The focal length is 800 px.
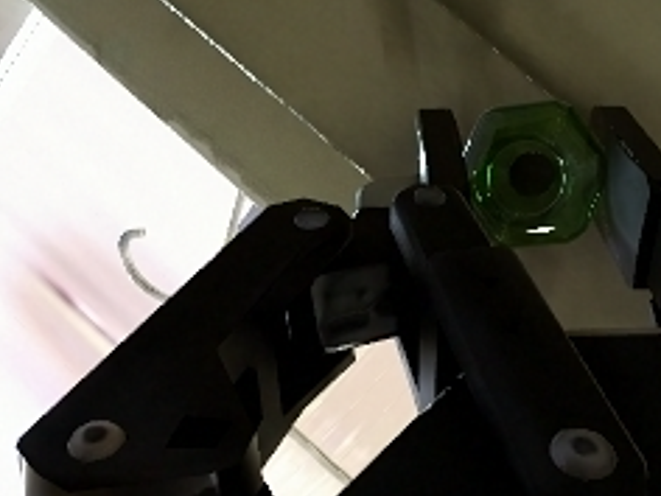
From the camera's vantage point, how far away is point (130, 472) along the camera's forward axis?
0.079 metres

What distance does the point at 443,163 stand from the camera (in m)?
0.138

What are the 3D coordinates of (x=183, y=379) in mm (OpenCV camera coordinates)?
(-16, 14, 90)

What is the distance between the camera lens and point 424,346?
0.359ft

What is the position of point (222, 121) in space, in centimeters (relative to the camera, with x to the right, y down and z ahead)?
(-3.8, -4.5, 28.4)

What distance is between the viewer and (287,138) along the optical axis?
10.97 inches

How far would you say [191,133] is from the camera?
0.947ft

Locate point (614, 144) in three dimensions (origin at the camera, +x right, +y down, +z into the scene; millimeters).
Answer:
(53, -19, 143)

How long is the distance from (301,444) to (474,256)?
1.839ft

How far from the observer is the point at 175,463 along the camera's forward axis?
80mm

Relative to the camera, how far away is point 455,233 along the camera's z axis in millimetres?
113

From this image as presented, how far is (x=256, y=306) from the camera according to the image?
0.332ft

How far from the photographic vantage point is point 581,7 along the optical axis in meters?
0.183
